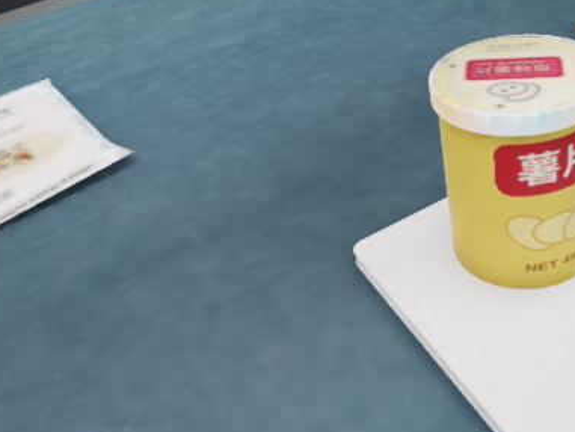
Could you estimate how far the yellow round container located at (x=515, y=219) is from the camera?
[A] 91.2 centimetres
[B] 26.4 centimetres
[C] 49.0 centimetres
B
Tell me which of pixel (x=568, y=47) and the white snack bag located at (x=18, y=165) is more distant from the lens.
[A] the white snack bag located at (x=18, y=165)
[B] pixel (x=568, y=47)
A
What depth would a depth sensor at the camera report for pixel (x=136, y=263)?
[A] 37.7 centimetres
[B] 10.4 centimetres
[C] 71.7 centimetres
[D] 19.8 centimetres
A
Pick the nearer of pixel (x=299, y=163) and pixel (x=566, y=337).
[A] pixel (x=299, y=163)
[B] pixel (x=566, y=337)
B
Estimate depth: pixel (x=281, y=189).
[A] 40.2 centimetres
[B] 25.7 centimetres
A
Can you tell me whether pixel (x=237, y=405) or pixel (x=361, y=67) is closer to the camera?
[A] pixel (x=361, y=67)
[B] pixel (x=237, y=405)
B
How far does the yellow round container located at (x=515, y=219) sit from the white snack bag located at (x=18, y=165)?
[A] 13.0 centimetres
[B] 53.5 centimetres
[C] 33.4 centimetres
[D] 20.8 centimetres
C
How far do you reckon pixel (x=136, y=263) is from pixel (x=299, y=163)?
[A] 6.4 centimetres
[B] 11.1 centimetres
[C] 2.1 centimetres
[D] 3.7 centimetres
B
